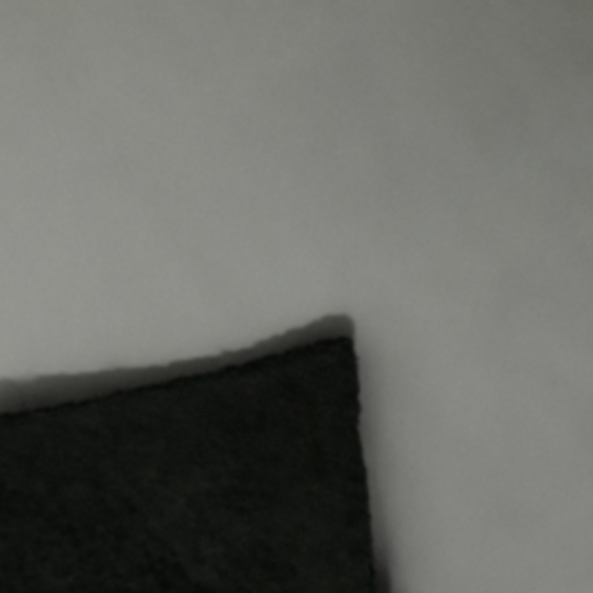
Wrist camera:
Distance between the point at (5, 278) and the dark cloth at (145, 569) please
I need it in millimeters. 99 mm.
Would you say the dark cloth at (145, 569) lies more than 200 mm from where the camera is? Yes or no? Yes.
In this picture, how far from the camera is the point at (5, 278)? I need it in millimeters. 448 mm.
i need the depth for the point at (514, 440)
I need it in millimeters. 398 mm.
